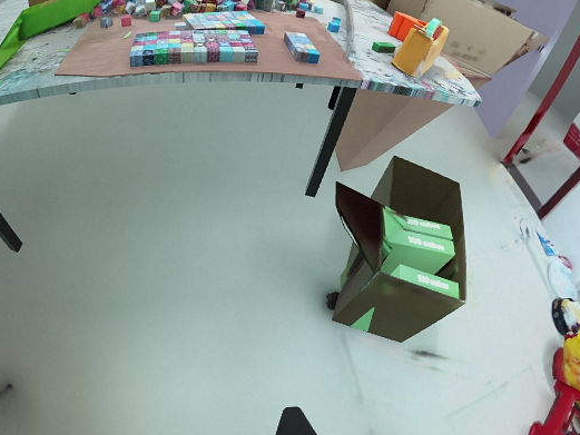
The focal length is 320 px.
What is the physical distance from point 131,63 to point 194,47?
102 millimetres

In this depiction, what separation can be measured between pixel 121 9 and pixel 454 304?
3.432 ft

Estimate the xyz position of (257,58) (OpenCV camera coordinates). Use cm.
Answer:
(-5.1, -26.7, 49.3)

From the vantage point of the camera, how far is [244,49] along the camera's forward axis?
1.521 feet

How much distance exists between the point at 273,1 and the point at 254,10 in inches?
2.03

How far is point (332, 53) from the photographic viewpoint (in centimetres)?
56.9

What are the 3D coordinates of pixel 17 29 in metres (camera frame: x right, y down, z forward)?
(-0.567, -0.406, 0.419)

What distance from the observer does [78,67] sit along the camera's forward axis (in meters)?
0.400

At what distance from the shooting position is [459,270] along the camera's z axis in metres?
0.776

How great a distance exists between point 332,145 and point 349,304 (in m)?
0.517

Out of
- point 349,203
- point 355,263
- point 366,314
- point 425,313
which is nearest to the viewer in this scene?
point 349,203

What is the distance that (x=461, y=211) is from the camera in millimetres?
884

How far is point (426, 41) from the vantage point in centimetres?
54.3

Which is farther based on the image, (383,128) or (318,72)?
(383,128)

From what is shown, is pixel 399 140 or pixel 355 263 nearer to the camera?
pixel 355 263

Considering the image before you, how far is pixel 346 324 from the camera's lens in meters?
0.939

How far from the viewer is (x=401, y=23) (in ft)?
2.384
